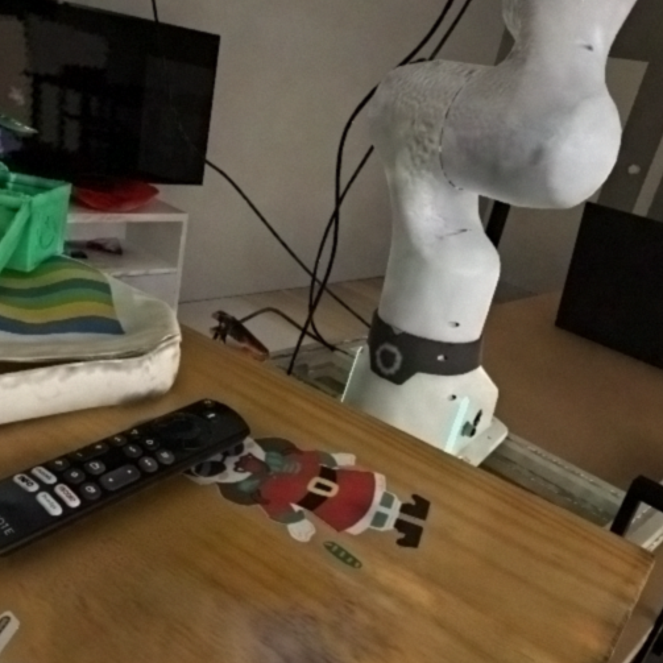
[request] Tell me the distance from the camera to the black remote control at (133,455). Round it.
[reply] 31 cm
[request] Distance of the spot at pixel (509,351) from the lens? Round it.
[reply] 128 cm
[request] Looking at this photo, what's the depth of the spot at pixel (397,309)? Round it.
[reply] 70 cm
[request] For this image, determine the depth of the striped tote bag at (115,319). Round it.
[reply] 48 cm
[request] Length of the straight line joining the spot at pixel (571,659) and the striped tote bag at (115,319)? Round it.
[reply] 36 cm
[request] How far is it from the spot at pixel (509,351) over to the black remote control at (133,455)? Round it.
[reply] 106 cm
